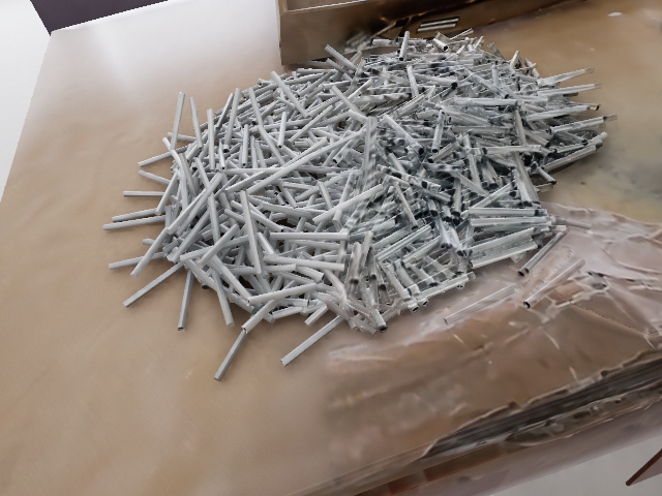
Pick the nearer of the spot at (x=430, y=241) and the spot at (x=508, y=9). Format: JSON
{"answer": "spot at (x=430, y=241)"}
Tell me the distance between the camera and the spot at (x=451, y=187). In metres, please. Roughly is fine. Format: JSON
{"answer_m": 0.23}
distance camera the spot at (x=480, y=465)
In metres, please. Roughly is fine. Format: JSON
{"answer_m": 0.18}
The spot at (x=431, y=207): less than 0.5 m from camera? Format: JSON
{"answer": true}
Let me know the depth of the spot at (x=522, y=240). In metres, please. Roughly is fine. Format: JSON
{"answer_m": 0.21}
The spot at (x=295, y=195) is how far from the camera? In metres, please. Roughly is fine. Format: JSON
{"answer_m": 0.25}
